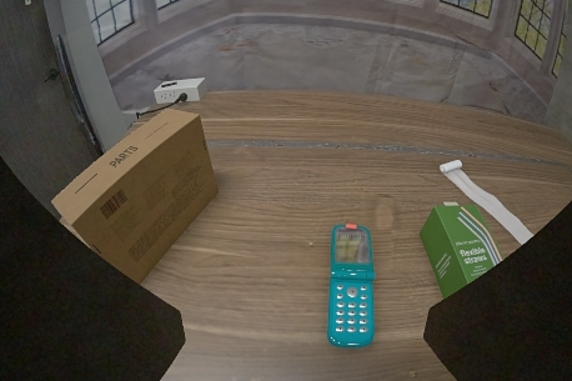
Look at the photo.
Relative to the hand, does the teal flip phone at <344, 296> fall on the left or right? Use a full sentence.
The teal flip phone at <344, 296> is positioned to the gripper's right.
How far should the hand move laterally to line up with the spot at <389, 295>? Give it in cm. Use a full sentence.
With respect to the gripper tips, the lateral displacement of the spot at <389, 295> is 10.9 cm right.
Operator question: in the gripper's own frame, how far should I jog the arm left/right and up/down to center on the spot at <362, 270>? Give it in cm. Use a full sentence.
It's 7.4 cm right and 6.5 cm down in the gripper's frame.
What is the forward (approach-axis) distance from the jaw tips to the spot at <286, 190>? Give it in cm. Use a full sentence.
The gripper's remaining advance to be level with the spot at <286, 190> is 34.5 cm.
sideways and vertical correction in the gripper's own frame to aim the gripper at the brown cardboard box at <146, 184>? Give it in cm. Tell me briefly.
Move the gripper 16.9 cm left and 3.4 cm up.
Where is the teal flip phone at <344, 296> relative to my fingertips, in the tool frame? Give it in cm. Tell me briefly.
You'd move 5.0 cm right, 8.8 cm down and 19.4 cm forward.
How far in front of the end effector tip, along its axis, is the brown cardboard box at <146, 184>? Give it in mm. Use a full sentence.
Projected onto the approach axis, the distance from the fingertips to the brown cardboard box at <146, 184> comes to 197 mm.
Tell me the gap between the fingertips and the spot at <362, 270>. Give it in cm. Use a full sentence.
Measured at the fingertips, my distance to the spot at <362, 270> is 23.5 cm.
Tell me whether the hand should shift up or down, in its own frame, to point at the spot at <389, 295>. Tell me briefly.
Shift down.
